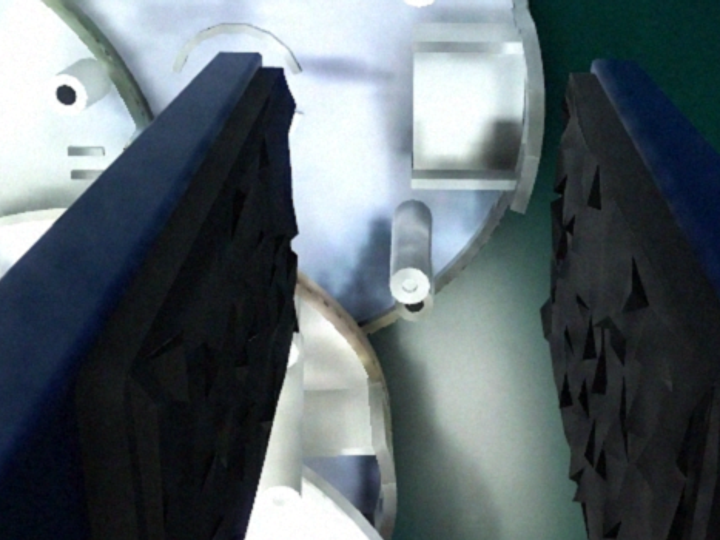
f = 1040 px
[request] Quick sanity check: is pixel <583, 68> closer than 1 inch to the end effector tips?
[reply] No
[request] Could you work out the full three-part move from my fingertips to pixel <292, 395>? Reply in plain English.
[reply] Estimate: 0.7 inches to the left, 1.6 inches down and 1.3 inches forward.
